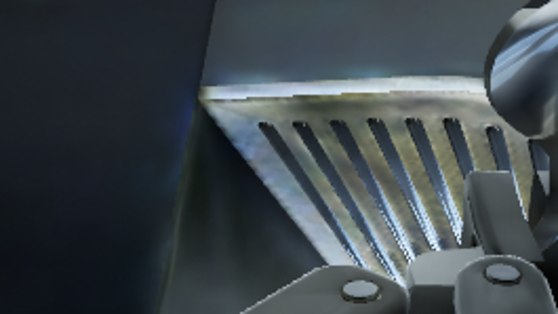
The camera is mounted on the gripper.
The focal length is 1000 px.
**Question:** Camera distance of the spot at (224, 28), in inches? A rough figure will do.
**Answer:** About 11in from the camera.

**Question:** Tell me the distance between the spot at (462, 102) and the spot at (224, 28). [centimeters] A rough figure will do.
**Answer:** I'd say 7cm.

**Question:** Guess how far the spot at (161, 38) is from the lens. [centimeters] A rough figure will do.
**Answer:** It's 29cm away.

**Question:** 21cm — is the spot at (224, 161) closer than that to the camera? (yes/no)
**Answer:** no

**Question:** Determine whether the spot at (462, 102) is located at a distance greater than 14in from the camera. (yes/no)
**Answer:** no

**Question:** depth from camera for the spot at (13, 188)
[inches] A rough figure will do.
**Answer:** It's about 11in away.

